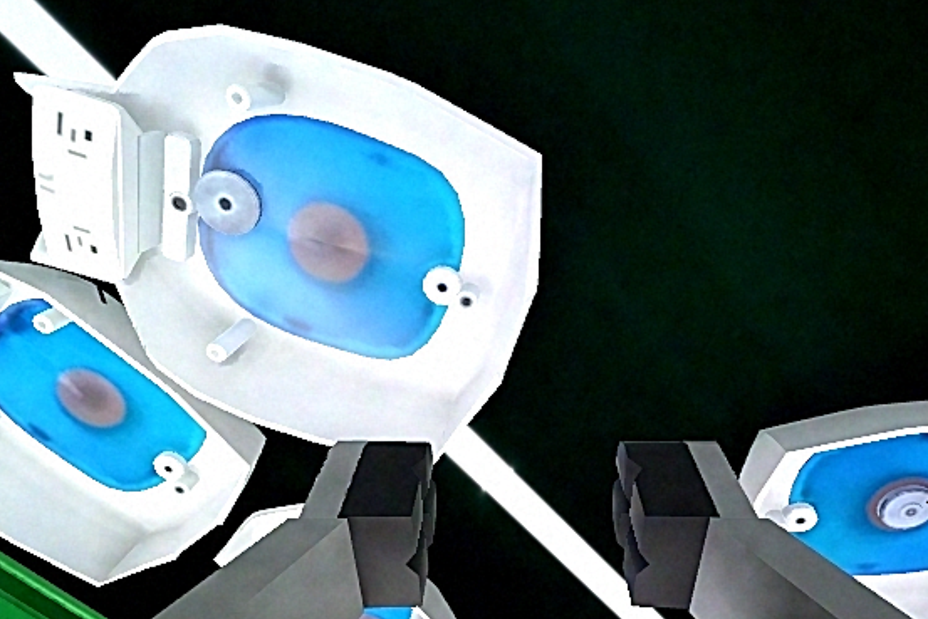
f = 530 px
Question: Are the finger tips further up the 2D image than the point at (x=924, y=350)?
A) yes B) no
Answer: B) no

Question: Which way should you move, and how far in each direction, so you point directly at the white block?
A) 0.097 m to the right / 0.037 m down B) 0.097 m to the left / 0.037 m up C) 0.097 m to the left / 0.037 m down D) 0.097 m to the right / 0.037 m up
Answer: B) 0.097 m to the left / 0.037 m up

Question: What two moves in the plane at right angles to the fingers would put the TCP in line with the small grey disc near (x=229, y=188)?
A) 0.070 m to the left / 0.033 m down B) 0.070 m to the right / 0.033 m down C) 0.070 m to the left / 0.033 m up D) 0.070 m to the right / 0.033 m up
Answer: C) 0.070 m to the left / 0.033 m up

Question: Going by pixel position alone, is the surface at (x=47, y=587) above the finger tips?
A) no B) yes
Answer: A) no

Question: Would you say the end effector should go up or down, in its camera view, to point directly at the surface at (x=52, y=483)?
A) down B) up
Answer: A) down

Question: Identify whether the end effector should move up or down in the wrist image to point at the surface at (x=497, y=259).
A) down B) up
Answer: B) up

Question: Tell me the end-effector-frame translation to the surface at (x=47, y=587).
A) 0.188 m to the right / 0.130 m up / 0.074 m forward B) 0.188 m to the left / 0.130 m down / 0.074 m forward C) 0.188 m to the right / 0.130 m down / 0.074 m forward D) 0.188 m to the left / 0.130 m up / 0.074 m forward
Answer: B) 0.188 m to the left / 0.130 m down / 0.074 m forward

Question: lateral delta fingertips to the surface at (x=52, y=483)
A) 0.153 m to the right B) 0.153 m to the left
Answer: B) 0.153 m to the left

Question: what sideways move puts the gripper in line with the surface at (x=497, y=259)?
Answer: 0.006 m to the left

